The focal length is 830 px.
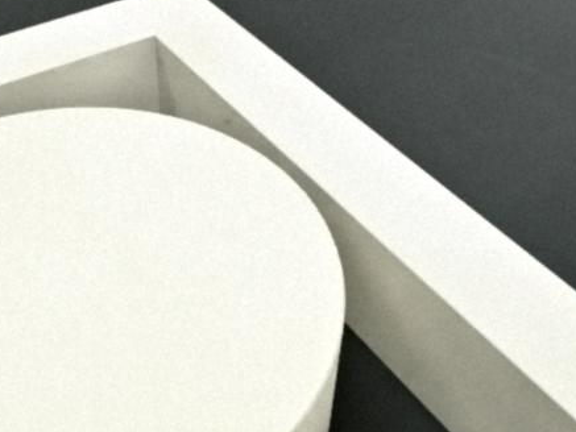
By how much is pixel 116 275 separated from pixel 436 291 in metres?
0.05

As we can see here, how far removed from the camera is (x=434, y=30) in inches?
10.28

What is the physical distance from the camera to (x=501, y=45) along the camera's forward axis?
0.26m

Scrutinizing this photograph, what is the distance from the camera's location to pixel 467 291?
14.3 centimetres

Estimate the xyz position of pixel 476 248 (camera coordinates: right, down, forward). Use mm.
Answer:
(33, 6, 150)

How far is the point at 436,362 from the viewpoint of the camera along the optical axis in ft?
0.49

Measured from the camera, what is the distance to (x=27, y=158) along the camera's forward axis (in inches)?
6.33

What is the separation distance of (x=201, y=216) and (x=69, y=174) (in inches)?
1.12

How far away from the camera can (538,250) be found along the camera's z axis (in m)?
0.19

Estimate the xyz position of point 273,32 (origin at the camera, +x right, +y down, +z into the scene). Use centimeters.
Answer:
(-0.5, -5.7, 25.8)

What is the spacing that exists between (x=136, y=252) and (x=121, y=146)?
0.03m

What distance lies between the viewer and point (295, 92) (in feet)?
0.60

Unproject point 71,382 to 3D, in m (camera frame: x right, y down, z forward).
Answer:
(-0.033, 0.025, 0.123)

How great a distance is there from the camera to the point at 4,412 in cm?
11.8

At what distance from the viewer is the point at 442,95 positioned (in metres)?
0.24
